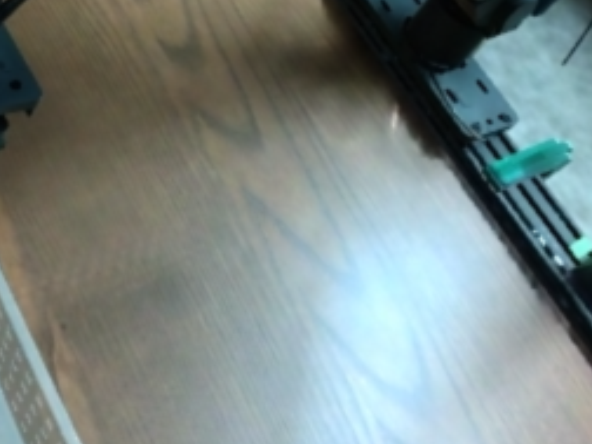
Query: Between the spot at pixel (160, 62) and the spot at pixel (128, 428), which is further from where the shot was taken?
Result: The spot at pixel (160, 62)
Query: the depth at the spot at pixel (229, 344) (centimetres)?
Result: 52.4 cm
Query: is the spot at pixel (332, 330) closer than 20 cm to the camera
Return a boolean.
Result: False
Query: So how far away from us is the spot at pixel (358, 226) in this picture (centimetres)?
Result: 61.6 cm
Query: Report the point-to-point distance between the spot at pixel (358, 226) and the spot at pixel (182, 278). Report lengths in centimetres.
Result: 16.2 cm
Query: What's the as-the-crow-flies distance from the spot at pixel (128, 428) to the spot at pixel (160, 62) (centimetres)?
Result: 30.5 cm
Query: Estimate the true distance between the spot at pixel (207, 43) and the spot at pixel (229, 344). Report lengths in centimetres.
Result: 27.6 cm
